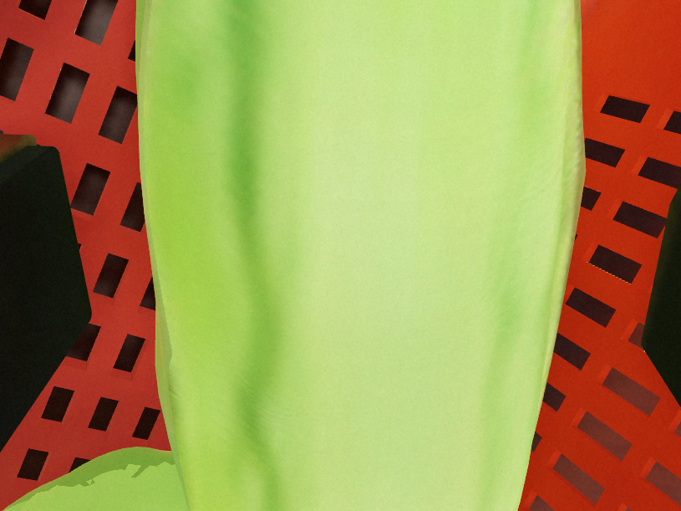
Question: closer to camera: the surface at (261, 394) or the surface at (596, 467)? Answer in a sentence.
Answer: In the comparison between the surface at (261, 394) and the surface at (596, 467), the closer to the camera is the surface at (261, 394).

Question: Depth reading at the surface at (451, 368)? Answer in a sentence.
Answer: Looking through the camera, the surface at (451, 368) is about 6.1 cm away.

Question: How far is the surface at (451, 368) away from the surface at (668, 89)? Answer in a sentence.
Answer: The 3D distance between the surface at (451, 368) and the surface at (668, 89) comes to 6.1 cm.

